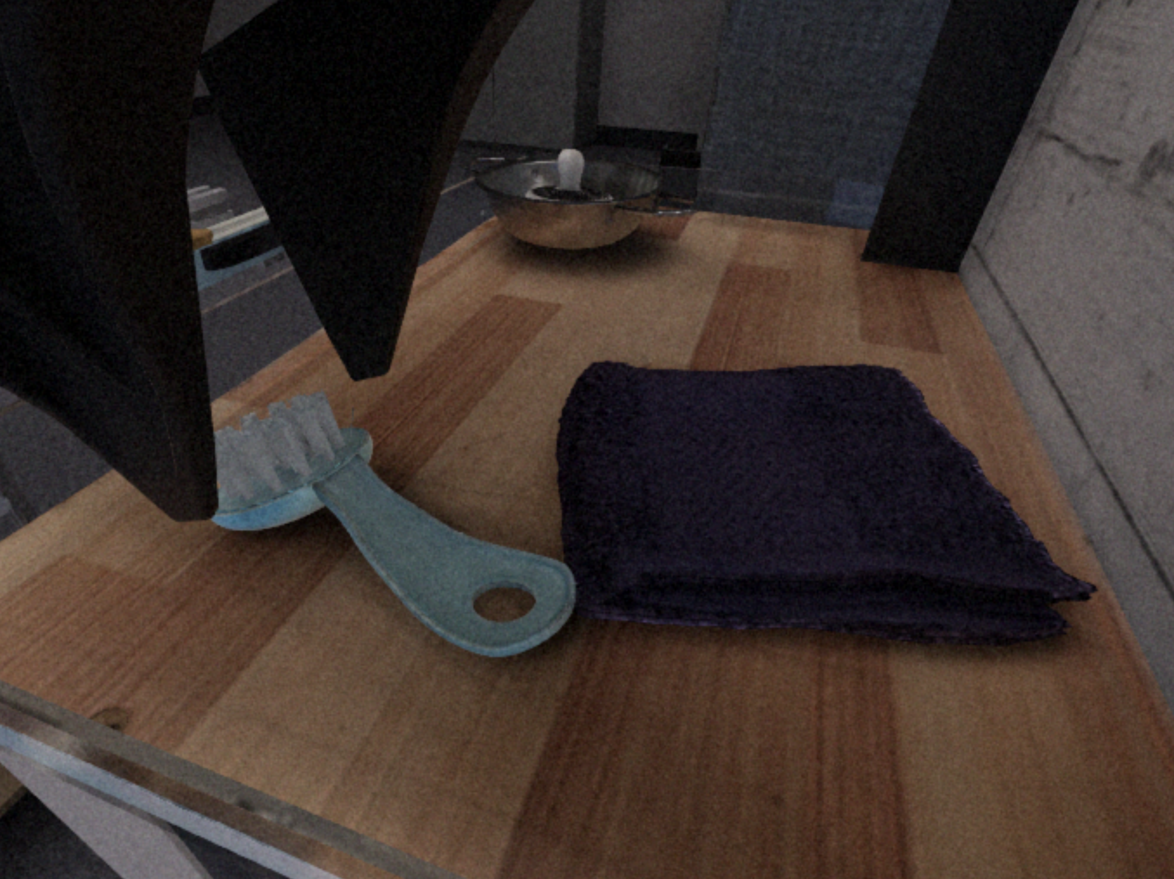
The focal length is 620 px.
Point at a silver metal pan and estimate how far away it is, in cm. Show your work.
Location: (604, 217)
Edges: (489, 202), (698, 205)
Apparent span = sqrt((698 - 489)^2 + (205 - 202)^2) = 209 px
Actual span ≈ 10.1 cm
Distance = focal length * actual span / apparent span = 620 * 10.1 / 209 = 30.0 cm
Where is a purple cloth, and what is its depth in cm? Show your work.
Location: (845, 508)
Edges: (556, 479), (1015, 512)
Apparent span = sqrt((1015 - 556)^2 + (512 - 479)^2) = 460 px
Actual span ≈ 11.2 cm
Distance = focal length * actual span / apparent span = 620 * 11.2 / 460 = 15.1 cm
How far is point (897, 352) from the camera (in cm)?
23.9
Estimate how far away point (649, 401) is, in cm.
18.9
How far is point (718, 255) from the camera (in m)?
0.322
